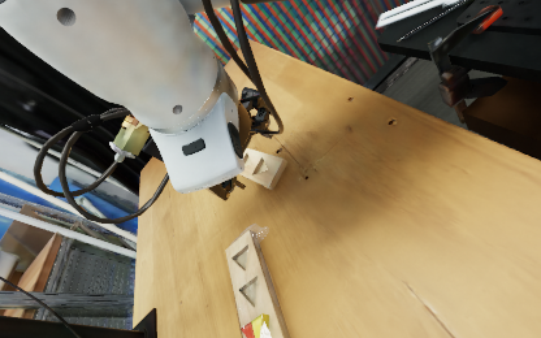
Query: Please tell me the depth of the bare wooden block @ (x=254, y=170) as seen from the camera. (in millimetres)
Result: 438 millimeters
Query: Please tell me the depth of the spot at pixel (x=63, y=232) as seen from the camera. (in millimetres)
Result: 1038 millimeters
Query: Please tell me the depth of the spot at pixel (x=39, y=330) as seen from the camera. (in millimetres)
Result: 323 millimeters
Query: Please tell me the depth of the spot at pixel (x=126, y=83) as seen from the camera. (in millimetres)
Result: 144 millimeters
